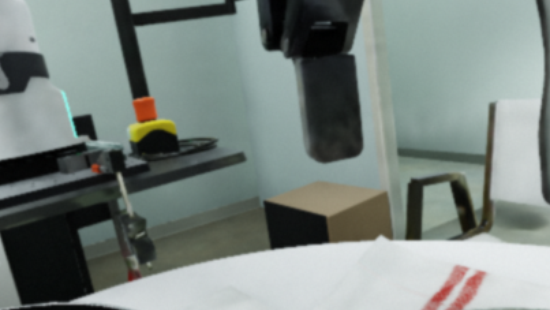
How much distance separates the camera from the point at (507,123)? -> 114.9 cm
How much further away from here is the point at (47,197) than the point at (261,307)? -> 11.3 cm
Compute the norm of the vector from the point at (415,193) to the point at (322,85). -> 104.8 cm
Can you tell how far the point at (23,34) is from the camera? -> 50.4 cm
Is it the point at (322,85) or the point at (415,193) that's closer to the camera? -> the point at (322,85)
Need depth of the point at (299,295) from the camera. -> 34.6 cm
